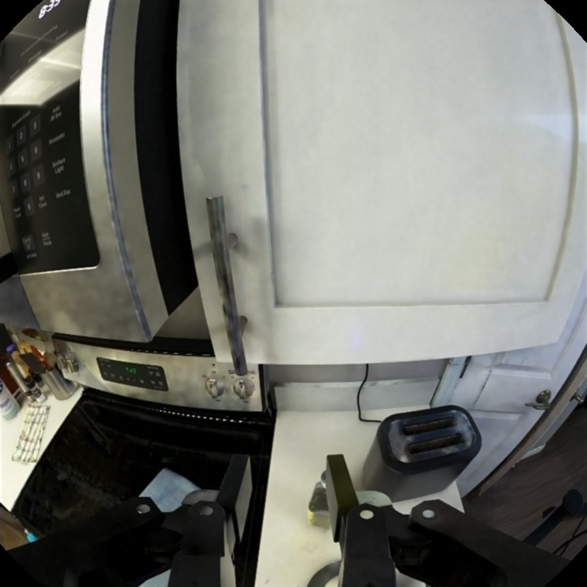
The vector from the white checkered cloth at <31, 437> to the door at <573, 382> has a length of 193.4 centimeters.
Of the pair the surface at <184, 75> and the black toaster at <424, 440>, the one farther out is the black toaster at <424, 440>.
Measured in 3D, the distance from the black toaster at <424, 440> to the surface at <184, 75> is 64.5 centimeters.
